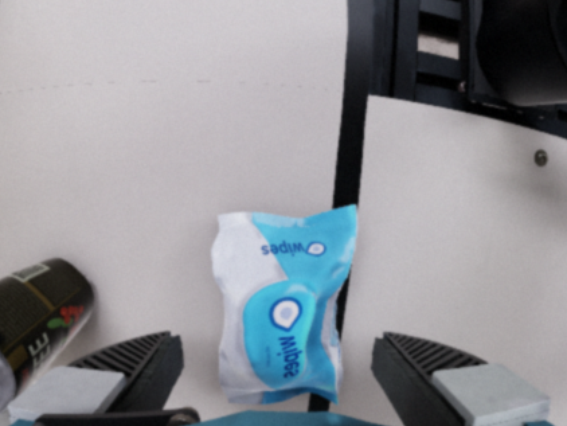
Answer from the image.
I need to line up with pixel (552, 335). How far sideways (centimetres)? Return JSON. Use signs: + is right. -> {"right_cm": 25.2}
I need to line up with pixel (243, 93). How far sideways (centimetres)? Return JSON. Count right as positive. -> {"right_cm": -2.3}
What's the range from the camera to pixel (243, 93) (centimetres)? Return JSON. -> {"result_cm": 23.0}
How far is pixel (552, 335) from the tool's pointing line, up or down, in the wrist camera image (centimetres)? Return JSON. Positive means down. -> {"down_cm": 3.8}
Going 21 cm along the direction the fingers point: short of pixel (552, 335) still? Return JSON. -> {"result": false}
